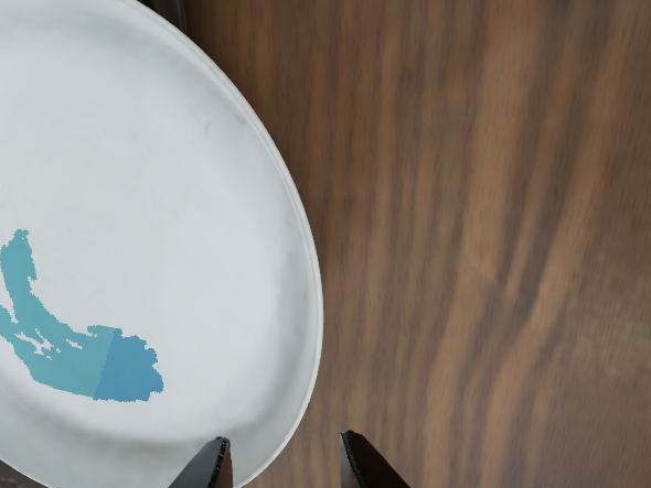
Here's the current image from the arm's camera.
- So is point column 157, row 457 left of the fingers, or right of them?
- Left
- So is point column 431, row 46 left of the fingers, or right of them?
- Right
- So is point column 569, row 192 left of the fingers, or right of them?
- Right
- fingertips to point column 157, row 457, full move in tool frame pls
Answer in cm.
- Left 5.2cm, down 6.9cm, forward 7.8cm
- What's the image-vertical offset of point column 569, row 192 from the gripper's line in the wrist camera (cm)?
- Up 3.8cm
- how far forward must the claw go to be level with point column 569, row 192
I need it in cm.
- Around 8.0cm
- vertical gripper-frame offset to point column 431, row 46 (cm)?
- Up 8.4cm
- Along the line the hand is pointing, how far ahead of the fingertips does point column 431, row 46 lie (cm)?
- Around 8.8cm
